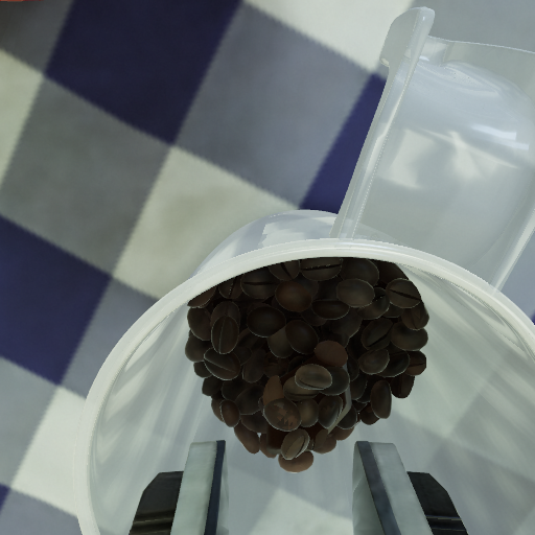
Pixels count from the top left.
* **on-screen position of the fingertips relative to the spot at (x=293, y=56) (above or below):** below
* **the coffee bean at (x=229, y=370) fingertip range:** 0.039 meters
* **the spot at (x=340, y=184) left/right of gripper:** right
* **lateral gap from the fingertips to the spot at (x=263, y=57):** 0.005 meters to the left
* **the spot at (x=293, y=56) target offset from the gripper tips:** 0.003 meters to the right, 0.083 meters up, 0.072 meters forward
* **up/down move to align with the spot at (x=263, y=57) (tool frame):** 0.083 meters up
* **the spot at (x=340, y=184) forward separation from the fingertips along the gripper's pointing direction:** 0.072 meters
